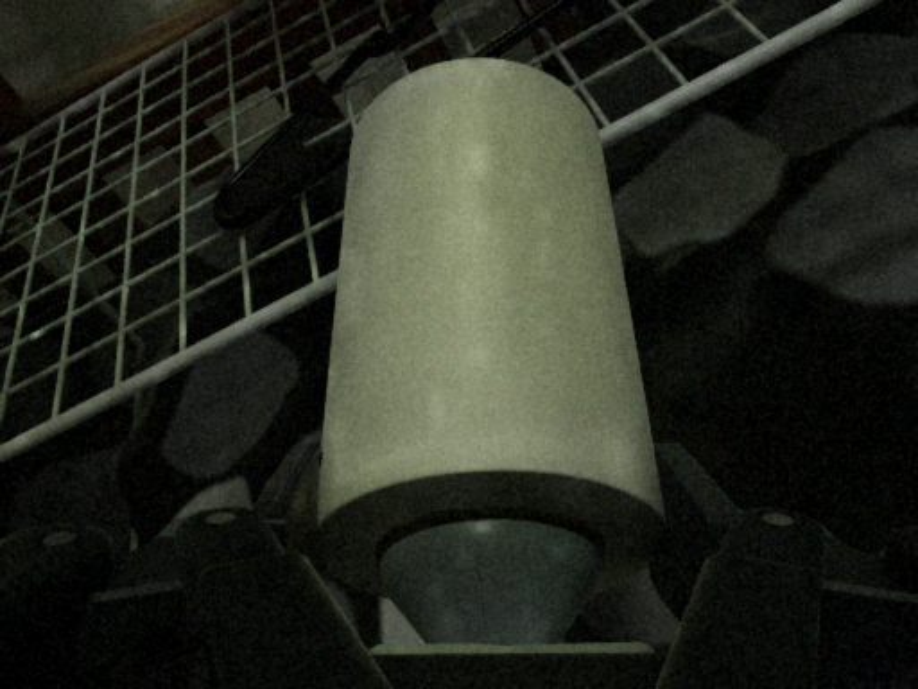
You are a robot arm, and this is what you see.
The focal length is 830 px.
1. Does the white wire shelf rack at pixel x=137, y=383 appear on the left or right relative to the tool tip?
Left
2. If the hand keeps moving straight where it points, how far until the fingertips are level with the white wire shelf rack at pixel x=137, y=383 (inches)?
4.9 inches
